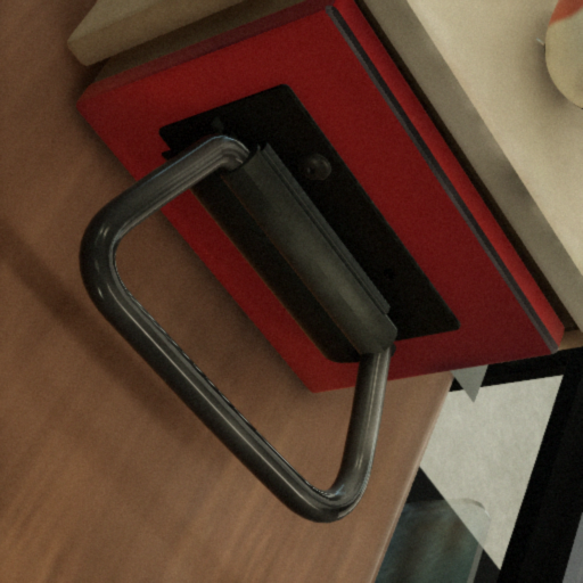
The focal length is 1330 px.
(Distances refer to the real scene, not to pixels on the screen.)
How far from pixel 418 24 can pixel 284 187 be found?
58mm

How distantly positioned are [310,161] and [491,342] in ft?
0.24

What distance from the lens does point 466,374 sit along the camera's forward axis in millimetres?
466

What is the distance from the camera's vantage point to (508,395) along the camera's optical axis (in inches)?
69.67

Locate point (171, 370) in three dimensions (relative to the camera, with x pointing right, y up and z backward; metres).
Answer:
(-0.027, -0.018, -0.302)

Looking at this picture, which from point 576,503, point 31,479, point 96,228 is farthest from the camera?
point 576,503

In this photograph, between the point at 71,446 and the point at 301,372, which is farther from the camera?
the point at 301,372

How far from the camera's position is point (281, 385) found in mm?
389

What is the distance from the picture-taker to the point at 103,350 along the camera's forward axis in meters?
0.34

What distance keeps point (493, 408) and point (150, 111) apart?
1446 millimetres

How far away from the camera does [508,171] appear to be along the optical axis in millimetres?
311

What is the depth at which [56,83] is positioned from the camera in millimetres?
342

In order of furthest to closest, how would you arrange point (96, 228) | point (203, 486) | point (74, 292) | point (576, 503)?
point (576, 503) > point (203, 486) > point (74, 292) > point (96, 228)

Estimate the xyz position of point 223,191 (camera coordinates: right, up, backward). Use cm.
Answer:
(-1.7, 2.5, -32.9)

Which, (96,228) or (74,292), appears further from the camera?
(74,292)

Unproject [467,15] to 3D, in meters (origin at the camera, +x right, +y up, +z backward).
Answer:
(0.040, 0.063, -0.305)

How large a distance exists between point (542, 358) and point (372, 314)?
0.33 meters

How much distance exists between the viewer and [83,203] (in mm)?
342

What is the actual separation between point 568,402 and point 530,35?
272 mm

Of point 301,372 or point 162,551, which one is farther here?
point 301,372

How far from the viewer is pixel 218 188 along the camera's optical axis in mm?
329

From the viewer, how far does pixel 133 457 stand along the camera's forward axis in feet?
1.11

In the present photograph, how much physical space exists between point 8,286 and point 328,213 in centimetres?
8.1
